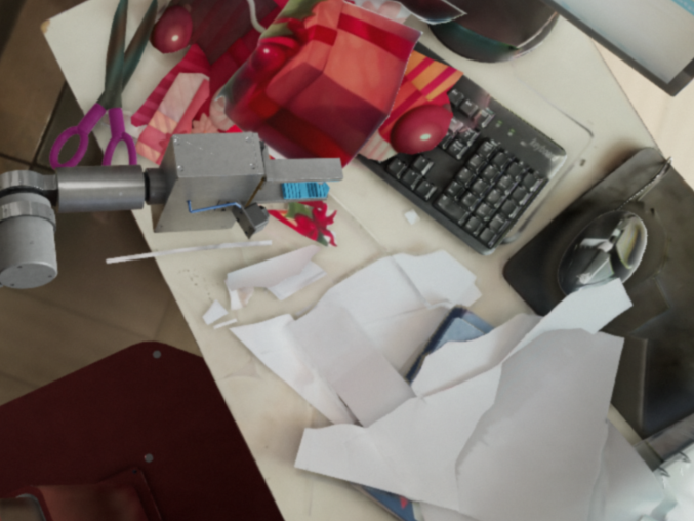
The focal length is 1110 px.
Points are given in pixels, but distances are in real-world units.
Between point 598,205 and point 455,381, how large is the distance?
249 millimetres

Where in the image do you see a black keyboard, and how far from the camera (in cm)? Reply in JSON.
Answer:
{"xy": [475, 191], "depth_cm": 119.6}

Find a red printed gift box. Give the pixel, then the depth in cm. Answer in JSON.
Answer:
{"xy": [324, 69], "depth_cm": 119.0}

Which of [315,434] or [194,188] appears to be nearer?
[194,188]

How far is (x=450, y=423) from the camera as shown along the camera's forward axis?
45.27 inches

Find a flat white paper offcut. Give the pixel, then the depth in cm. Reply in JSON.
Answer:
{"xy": [393, 299], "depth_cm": 119.0}

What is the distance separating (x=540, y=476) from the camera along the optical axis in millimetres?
1126

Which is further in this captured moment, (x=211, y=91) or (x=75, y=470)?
(x=75, y=470)

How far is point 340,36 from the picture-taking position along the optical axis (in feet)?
3.948

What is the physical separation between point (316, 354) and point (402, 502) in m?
0.175

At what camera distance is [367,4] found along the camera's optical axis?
4.034 ft

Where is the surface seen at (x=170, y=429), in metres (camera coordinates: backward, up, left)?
(-1.678, -0.255, 0.267)

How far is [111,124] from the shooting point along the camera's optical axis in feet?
3.983

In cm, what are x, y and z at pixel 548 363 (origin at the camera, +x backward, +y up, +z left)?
(-115.4, -10.6, -20.8)

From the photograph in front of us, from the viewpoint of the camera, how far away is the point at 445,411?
1.152m

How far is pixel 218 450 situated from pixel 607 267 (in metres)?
0.744

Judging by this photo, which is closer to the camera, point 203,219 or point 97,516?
point 203,219

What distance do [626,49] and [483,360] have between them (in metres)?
0.356

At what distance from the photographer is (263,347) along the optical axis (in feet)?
3.870

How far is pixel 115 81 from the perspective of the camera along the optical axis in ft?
4.024

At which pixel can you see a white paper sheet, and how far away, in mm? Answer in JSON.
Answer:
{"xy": [512, 443], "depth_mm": 1139}
